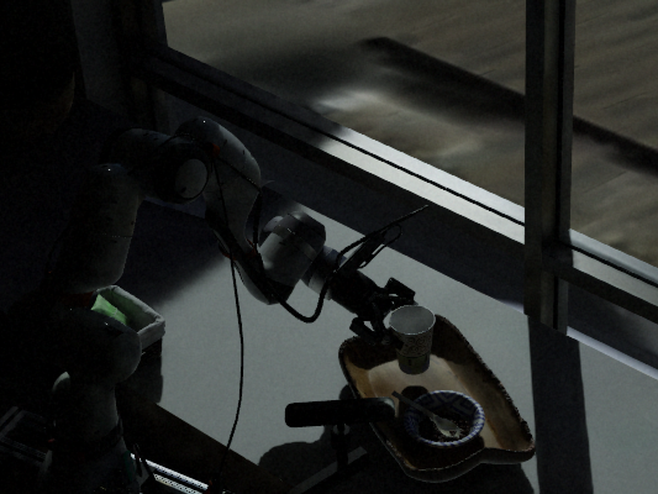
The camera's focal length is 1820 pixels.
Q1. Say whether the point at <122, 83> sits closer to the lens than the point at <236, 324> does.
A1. No

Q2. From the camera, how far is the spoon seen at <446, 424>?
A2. Approx. 11.1 ft

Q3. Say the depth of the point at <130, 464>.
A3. Approx. 10.7 ft

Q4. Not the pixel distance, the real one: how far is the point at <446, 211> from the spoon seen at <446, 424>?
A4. Approx. 2.1 ft

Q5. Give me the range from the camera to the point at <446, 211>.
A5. Approx. 12.7 ft

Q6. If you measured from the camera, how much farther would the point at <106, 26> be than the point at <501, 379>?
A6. Approx. 2.7 ft

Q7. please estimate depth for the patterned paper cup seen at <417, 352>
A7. Approx. 11.3 ft

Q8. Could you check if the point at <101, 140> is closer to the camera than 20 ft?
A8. Yes

